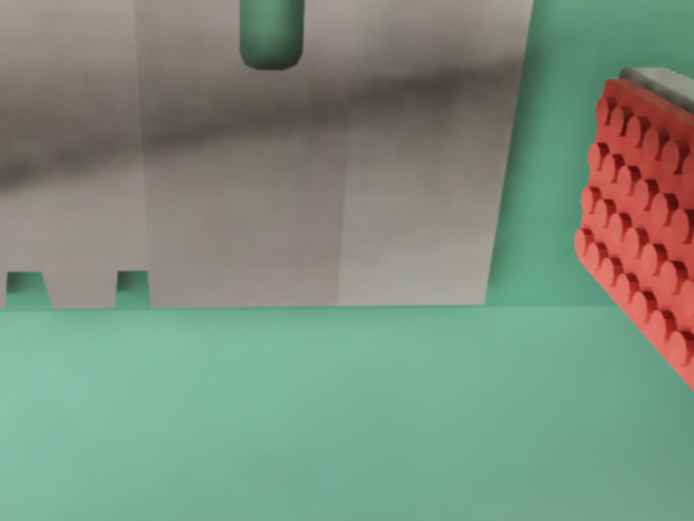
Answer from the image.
Input: What's the z-distance of the spot at <24, 207> from the camera? Measure in centimetres. Just the number.
Output: 10.7
Input: the depth at the spot at <170, 133>? Measure in centimetres. Just the number.
Output: 10.5
Input: For this image, is the spot at <49, 240> less than 8.6 cm away from the camera? Reply YES or NO.
Output: NO
Input: Estimate the distance that separates the spot at <428, 142> and the spot at <24, 207>. Measure in centimetres. Just the number.
Output: 5.3
Input: Distance of the spot at <428, 142> from the lens? Measure in centimetres. Just the number.
Output: 11.0
Input: I'm wondering how far the spot at <211, 113> is from the spot at <49, 240>. Measure in centimetres. Just the number.
Output: 2.8
Input: Taking 20 cm as the threshold, is the spot at <202, 133> beyond it from the camera? Reply YES or NO.
Output: NO
Input: How far back from the lens is the spot at <370, 298>? Measure in centimetres. Just the number.
Output: 12.1
